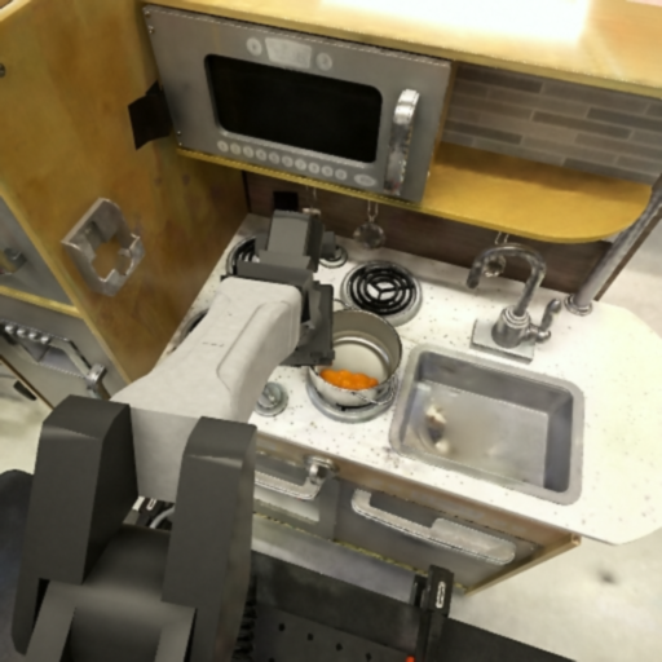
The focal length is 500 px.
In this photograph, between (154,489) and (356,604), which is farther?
(356,604)

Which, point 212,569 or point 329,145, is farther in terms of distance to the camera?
point 329,145

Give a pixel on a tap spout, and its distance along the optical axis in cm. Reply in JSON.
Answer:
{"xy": [528, 288], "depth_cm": 65.8}

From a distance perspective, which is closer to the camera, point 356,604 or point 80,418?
point 80,418

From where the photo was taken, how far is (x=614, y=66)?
422 mm

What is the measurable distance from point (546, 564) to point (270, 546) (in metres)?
0.62

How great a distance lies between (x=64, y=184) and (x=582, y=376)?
70.6cm

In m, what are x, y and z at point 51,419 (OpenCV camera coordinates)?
(-0.122, 0.038, 0.218)

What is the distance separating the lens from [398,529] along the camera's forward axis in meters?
0.74

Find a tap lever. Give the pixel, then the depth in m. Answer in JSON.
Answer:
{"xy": [541, 332], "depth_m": 0.718}

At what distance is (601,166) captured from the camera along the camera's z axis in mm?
609

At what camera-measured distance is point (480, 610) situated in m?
1.06

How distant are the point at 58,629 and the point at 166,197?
1.738 ft

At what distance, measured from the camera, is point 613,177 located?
61.5 centimetres

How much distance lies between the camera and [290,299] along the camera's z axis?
1.221ft

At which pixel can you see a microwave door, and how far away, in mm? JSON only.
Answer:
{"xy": [352, 96], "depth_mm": 506}

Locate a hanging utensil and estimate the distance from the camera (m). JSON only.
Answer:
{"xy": [367, 235], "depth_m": 0.785}

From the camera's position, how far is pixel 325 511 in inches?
35.92

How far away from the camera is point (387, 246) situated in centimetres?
87.0

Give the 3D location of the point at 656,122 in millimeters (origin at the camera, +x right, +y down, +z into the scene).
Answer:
(357, -229, 550)

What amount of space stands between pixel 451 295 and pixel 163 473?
0.65m
